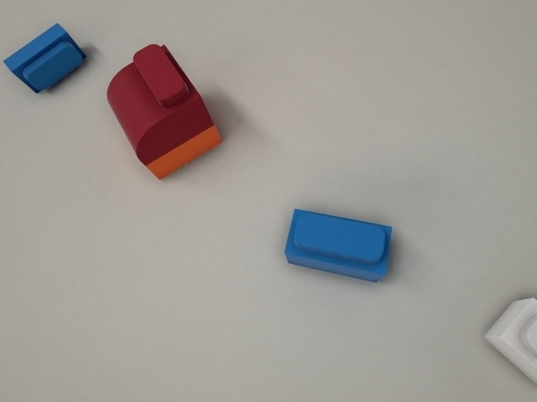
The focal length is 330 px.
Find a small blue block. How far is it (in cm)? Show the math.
Location: (57, 48)
Edges: (19, 79), (73, 39)
Size in the image = √((73 - 19)² + (79 - 39)²) = 67 px
True size ≈ 3.1 cm
Depth = focal length · true size / size in the image = 330 · 3.1 / 67 = 15.3 cm
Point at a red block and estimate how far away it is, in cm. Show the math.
Location: (155, 121)
Edges: (123, 130), (194, 87)
Size in the image = √((194 - 123)² + (130 - 87)²) = 83 px
True size ≈ 3.1 cm
Depth = focal length · true size / size in the image = 330 · 3.1 / 83 = 12.3 cm
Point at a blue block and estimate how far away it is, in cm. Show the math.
Location: (357, 258)
Edges: (287, 236), (388, 255)
Size in the image = √((388 - 287)² + (255 - 236)²) = 103 px
True size ≈ 3.1 cm
Depth = focal length · true size / size in the image = 330 · 3.1 / 103 = 9.9 cm
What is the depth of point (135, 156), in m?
0.14
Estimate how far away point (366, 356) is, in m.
0.10
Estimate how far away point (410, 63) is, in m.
0.14
